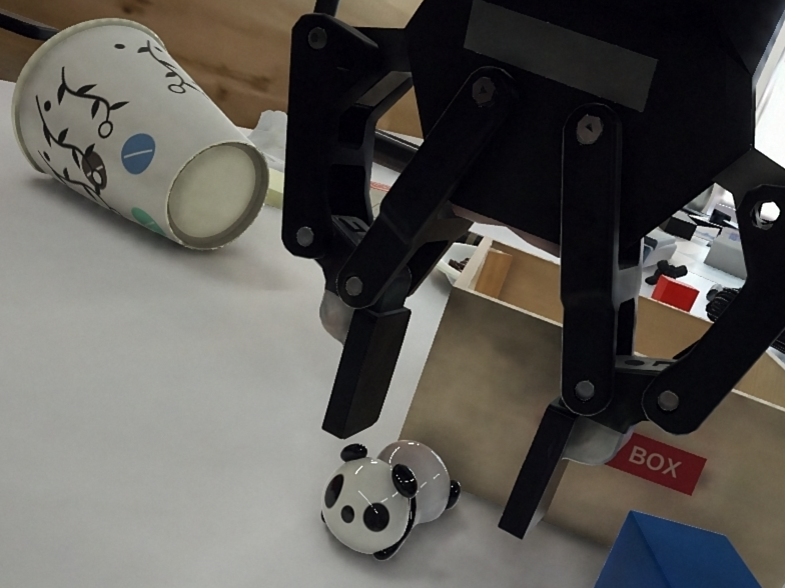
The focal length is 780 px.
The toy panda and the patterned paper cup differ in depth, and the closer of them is the toy panda.
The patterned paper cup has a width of 8.3 cm.
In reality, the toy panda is 2.8 cm wide.
